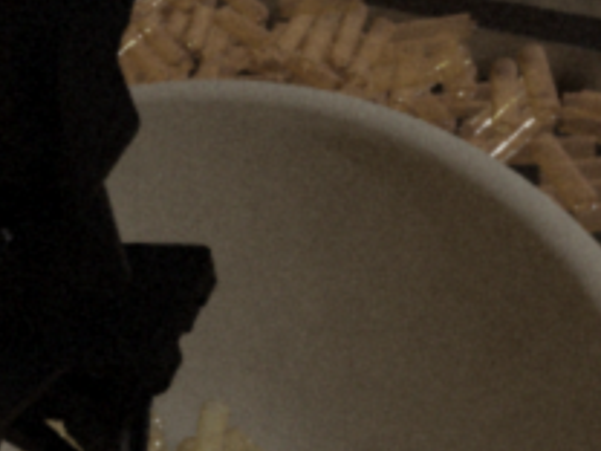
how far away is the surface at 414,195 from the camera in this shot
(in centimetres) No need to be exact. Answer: The image puts the surface at 414,195 at a depth of 40 centimeters.
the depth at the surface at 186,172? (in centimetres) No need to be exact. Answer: The surface at 186,172 is at a depth of 45 centimeters.
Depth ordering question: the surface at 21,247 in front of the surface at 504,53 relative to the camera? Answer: yes
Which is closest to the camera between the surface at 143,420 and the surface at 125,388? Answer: Out of the surface at 143,420 and the surface at 125,388, closest to the camera is the surface at 125,388.
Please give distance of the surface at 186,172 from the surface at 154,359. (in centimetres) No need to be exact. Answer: Straight-line distance, the surface at 186,172 to the surface at 154,359: 19 centimeters.
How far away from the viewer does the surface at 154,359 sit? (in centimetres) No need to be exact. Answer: From where the picture was taken, the surface at 154,359 is about 27 centimeters away.
